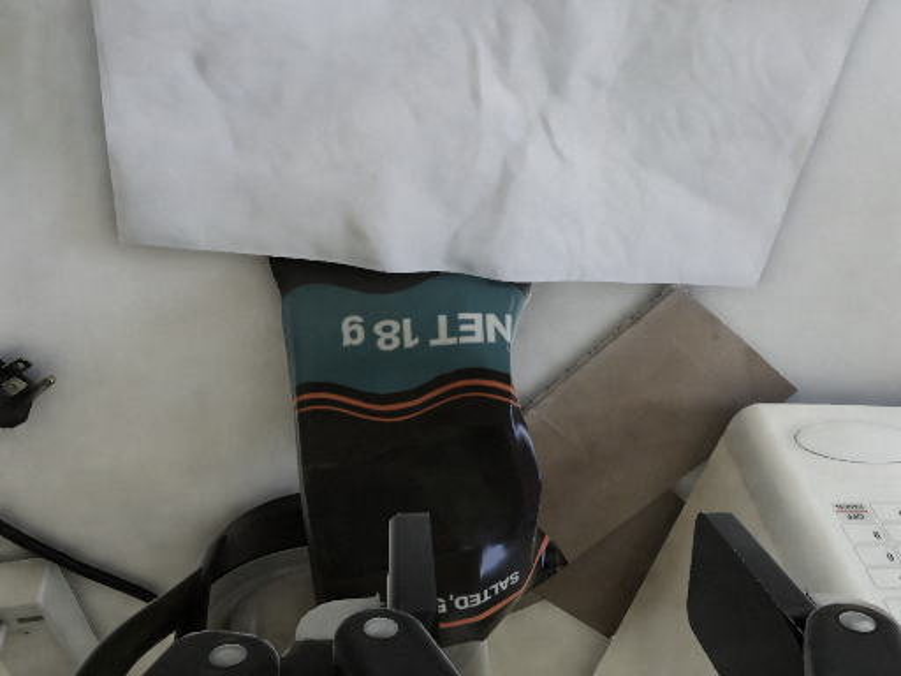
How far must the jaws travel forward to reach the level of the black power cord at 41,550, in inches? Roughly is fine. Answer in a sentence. Along where the gripper points, the separation between its tips and the black power cord at 41,550 is 12 inches.
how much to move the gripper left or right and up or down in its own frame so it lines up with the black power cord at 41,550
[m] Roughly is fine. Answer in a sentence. It's 0.21 meters to the left and 0.14 meters down in the gripper's frame.
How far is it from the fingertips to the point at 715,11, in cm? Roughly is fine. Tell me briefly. The point at 715,11 lies roughly 26 centimeters from the fingertips.
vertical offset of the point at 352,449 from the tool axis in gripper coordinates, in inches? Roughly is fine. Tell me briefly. Go 2 inches down.
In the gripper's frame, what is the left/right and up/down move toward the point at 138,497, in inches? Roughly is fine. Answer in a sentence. The gripper should go 6 inches to the left and 4 inches down.
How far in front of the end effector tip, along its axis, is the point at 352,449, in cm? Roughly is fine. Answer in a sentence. Along the tool axis, the point at 352,449 sits beyond the tool tip by 22 centimeters.
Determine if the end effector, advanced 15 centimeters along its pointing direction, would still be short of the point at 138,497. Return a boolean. True
